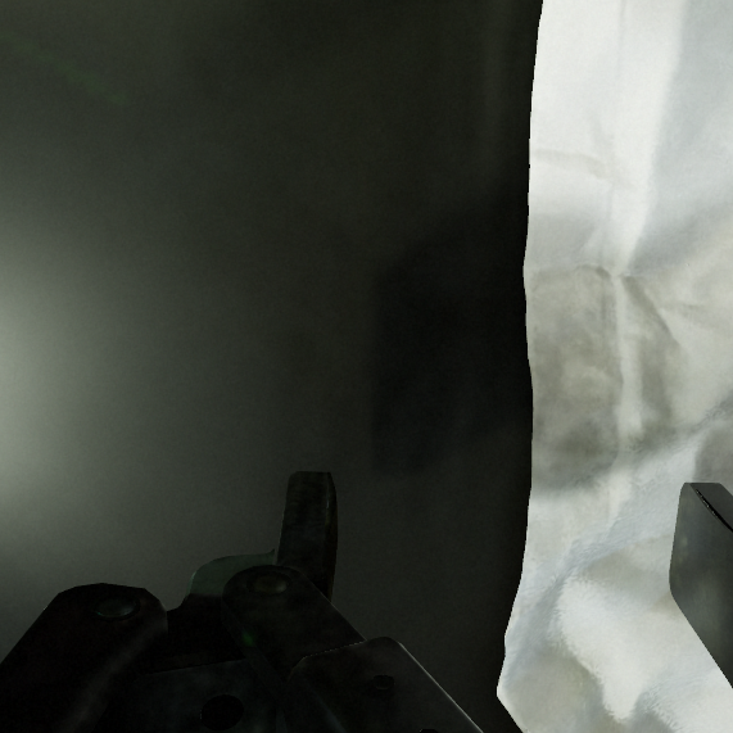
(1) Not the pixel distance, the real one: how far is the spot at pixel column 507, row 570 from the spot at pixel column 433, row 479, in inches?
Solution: 1.0
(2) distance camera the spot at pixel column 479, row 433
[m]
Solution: 0.190
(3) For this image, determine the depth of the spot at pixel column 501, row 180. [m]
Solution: 0.176
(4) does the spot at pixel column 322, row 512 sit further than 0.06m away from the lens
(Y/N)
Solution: Y
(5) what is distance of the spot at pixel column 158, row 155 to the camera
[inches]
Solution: 6.8
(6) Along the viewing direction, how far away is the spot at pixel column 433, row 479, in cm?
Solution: 19.3
